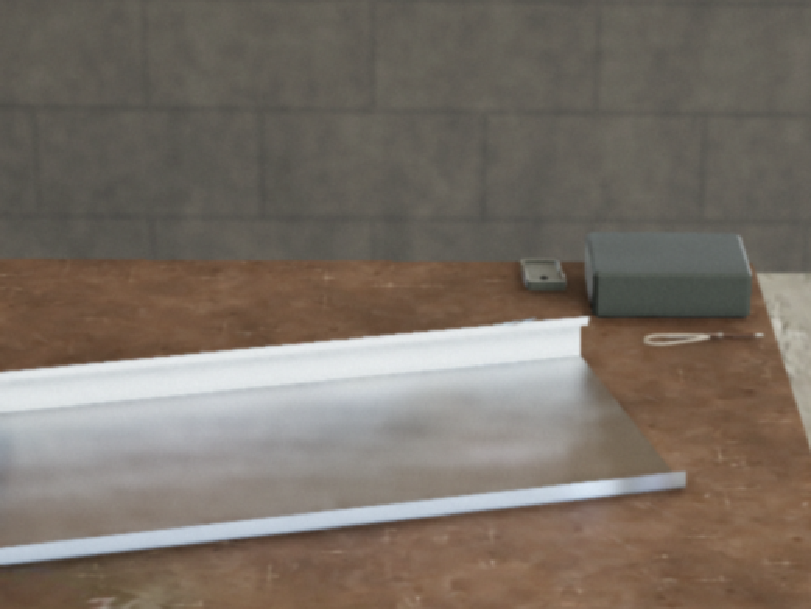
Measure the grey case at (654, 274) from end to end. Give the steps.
Physical span ≈ 18.9 cm
Edge pixels: (585, 274), (751, 274)
Apparent span = 751 - 585 = 166 px
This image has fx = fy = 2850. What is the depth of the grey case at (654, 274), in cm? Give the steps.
Distance from the camera = focal length × physical span / apparent span = 2850 × 18.9 / 166 = 324.5 cm
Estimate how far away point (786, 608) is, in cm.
262.7
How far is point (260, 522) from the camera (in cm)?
270.6
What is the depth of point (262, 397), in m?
2.990
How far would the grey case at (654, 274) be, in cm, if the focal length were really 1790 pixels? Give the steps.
Distance from the camera = focal length × physical span / apparent span = 1790 × 18.9 / 166 = 203.8 cm
